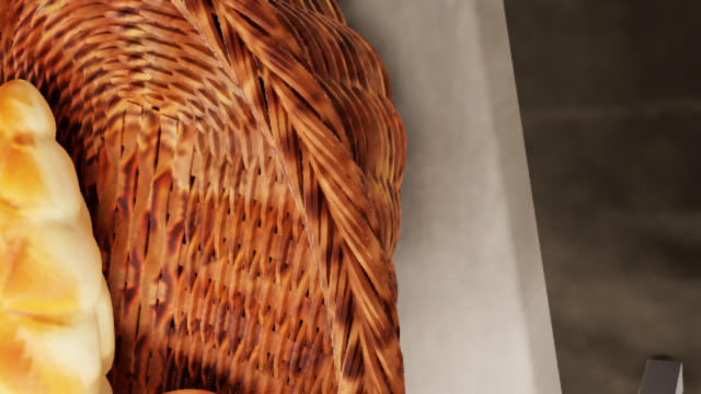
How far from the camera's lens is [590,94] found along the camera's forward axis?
0.945 metres

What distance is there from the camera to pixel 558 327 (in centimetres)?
104.0

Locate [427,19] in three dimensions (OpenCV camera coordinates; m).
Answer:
(0.020, -0.046, 0.193)

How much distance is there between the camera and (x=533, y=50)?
96.5 centimetres

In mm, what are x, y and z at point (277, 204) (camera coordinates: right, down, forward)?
(-22, 2, 223)

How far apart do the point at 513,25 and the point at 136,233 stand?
0.807 meters

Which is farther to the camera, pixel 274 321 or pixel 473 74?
pixel 274 321

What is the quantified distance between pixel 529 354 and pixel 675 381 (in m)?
0.821

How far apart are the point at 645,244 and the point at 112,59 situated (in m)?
0.856

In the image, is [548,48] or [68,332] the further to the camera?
[548,48]

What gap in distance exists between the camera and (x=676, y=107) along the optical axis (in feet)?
2.958

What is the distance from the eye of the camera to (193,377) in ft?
0.839

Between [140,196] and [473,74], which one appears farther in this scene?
[140,196]

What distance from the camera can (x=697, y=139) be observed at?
0.899 metres

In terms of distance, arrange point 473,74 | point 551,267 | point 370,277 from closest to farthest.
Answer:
point 370,277
point 473,74
point 551,267

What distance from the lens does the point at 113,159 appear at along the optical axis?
0.822 feet

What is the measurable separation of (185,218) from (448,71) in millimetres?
101

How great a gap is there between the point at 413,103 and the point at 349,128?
1.48 inches

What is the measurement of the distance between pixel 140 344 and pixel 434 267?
4.63 inches

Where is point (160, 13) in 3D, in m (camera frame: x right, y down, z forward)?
(-0.057, -0.055, 0.225)

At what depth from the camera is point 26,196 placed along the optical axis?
0.232 meters

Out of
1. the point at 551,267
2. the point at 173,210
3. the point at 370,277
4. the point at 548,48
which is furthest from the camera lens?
the point at 551,267

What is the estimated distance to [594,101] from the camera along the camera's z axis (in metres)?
0.945
